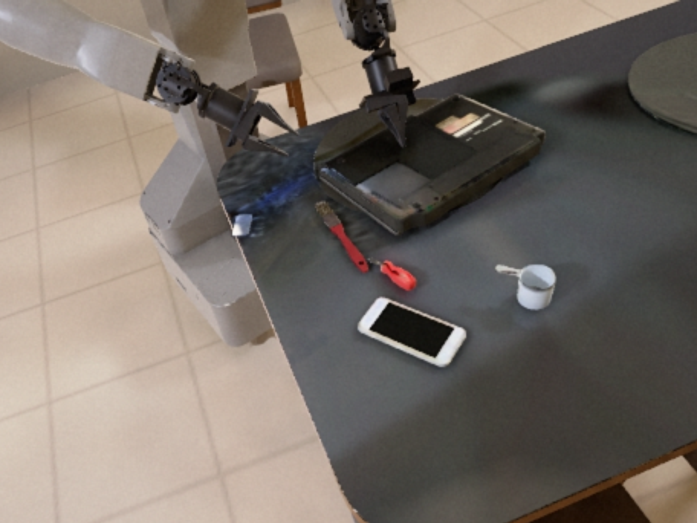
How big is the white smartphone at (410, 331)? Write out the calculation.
Real span ≈ 14.6 cm
Edge pixels: (366, 313), (457, 350)
Span in the image = √((457 − 366)² + (350 − 313)²) = 98 px
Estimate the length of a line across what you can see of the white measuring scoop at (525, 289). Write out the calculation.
Real span ≈ 5.7 cm
Edge pixels: (525, 267), (525, 307)
Span in the image = 307 − 267 = 40 px
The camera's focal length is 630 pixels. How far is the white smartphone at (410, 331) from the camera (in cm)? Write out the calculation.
Distance from the camera = focal length × real span / span in the image = 630 × 14.6 / 98 = 93.9 cm
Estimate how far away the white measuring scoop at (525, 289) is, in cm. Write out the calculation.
Distance from the camera = focal length × real span / span in the image = 630 × 5.7 / 40 = 89.8 cm
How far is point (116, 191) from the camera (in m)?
2.613
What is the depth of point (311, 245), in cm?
108.0
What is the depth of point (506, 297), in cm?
93.5
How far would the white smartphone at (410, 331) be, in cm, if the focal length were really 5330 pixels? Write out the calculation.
Distance from the camera = focal length × real span / span in the image = 5330 × 14.6 / 98 = 794.1 cm
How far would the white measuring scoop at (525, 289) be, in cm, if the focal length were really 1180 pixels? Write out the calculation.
Distance from the camera = focal length × real span / span in the image = 1180 × 5.7 / 40 = 168.2 cm
